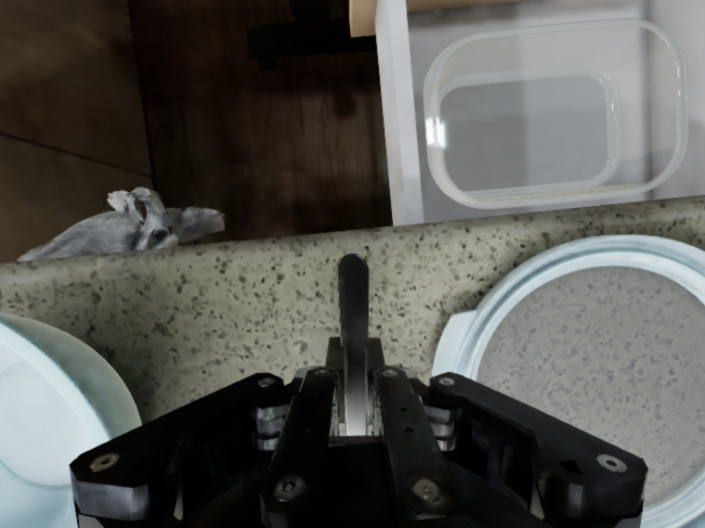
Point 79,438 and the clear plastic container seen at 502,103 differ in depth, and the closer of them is point 79,438.
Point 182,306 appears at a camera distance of 0.219 m.
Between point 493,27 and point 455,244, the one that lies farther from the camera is point 493,27.
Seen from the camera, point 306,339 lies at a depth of 0.221 m.
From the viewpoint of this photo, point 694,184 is 0.303 m away.
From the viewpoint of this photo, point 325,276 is 0.219 m away.
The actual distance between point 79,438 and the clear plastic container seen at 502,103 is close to 0.396 m.
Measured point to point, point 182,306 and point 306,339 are 0.074 m apart.
